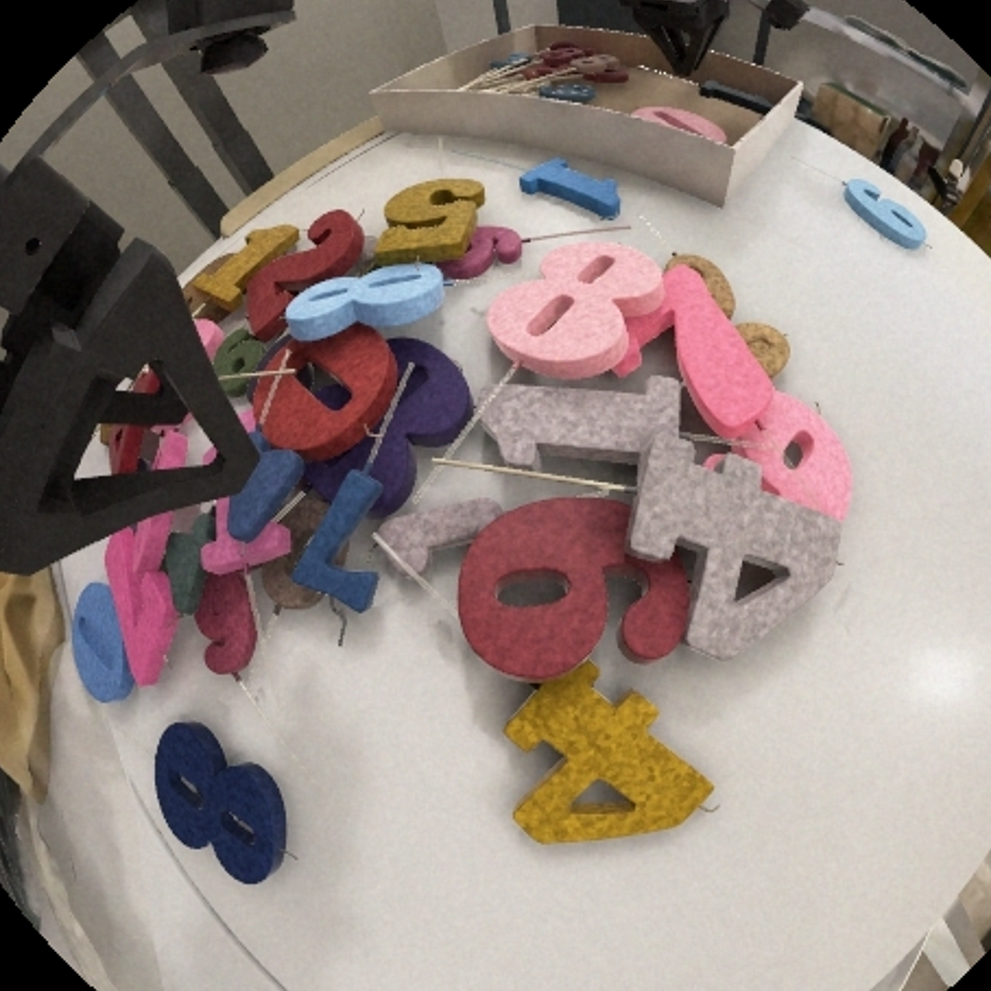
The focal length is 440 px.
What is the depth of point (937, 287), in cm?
17.4
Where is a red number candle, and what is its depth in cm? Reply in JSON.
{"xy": [295, 418], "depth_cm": 15.8}
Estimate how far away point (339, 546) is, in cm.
14.8
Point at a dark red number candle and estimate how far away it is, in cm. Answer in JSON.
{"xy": [542, 638], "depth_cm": 12.5}
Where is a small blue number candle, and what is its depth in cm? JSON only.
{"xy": [260, 487], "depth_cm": 14.4}
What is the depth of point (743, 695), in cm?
13.5
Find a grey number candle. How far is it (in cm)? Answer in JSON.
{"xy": [806, 559], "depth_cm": 12.3}
